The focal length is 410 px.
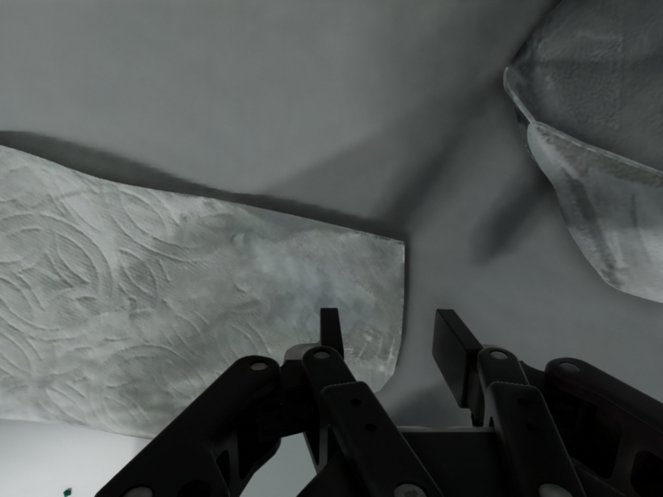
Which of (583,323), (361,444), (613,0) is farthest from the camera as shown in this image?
(583,323)

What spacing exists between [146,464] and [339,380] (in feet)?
0.16

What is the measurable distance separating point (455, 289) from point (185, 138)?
13.2 centimetres

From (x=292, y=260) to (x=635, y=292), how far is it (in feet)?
0.46

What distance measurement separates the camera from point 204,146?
0.16m

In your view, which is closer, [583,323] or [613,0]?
[613,0]

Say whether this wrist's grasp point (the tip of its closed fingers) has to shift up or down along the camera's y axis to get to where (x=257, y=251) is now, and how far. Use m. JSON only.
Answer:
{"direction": "up", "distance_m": 0.033}

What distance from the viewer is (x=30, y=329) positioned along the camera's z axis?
0.18m

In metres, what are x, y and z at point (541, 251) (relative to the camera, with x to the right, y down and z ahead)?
(0.092, 0.001, 0.181)

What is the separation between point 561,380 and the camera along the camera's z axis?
0.12 m

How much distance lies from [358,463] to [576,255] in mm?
151

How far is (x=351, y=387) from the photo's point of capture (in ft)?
0.33

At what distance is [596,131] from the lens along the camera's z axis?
155 mm

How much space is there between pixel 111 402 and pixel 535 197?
0.22 metres

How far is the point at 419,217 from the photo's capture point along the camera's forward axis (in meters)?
0.17

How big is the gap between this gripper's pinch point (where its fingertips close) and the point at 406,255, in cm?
3.4

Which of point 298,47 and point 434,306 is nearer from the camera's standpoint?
point 298,47

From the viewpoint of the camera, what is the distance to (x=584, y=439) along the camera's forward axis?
0.12 metres

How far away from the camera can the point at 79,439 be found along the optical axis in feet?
0.74

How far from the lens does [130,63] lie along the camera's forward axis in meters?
0.15

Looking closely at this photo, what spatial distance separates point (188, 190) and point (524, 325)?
16.5cm

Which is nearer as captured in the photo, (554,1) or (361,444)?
(361,444)

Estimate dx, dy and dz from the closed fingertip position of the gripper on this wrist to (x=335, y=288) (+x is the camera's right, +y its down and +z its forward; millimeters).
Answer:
(-21, -17, 12)

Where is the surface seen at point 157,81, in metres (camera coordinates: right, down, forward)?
(-0.064, -0.061, 0.151)

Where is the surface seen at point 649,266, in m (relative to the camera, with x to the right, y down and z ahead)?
(0.117, 0.007, 0.151)

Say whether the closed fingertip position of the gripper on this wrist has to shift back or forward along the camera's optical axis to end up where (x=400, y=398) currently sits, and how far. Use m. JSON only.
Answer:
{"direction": "forward", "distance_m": 0.043}

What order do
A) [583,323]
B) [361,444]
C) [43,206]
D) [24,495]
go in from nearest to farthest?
[361,444] < [43,206] < [583,323] < [24,495]
